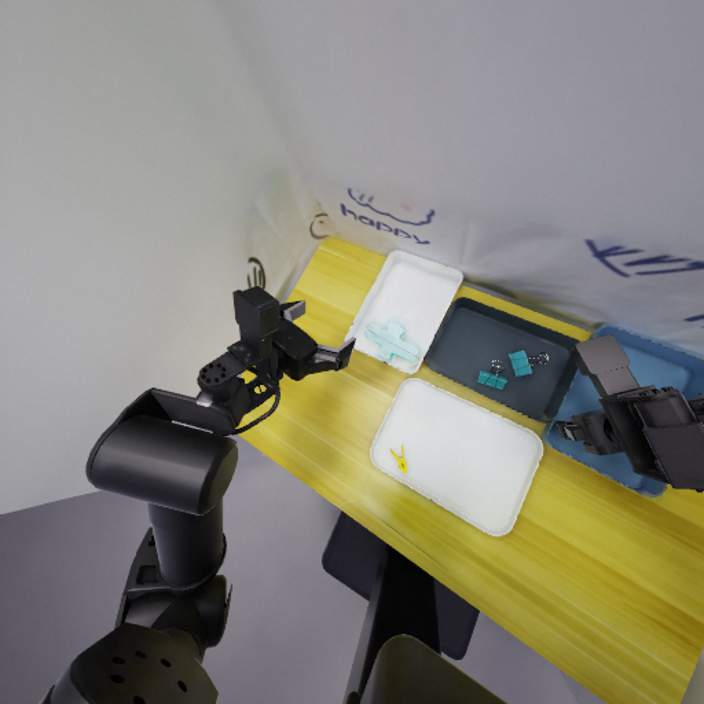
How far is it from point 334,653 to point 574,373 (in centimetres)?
151.3

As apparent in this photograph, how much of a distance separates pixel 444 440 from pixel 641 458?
1.003 ft

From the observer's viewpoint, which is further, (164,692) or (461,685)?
(461,685)

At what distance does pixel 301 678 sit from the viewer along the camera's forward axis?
1186 millimetres

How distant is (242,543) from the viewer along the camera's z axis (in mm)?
1374

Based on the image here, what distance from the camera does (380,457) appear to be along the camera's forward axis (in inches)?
24.20

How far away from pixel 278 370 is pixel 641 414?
0.429 m

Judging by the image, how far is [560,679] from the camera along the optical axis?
1001 mm

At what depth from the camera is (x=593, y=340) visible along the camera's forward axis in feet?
1.208

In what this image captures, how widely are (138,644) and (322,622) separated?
1.455 m

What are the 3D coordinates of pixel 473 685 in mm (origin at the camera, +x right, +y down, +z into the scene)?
(130, 356, 290)

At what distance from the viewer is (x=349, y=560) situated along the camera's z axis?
1044 mm

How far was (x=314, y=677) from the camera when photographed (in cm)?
117.7

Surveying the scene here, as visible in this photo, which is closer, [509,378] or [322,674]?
[509,378]

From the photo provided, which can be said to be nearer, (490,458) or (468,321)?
(490,458)

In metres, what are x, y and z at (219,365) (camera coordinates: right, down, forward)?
(-0.155, 0.015, 0.317)

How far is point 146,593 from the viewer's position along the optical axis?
1.172ft
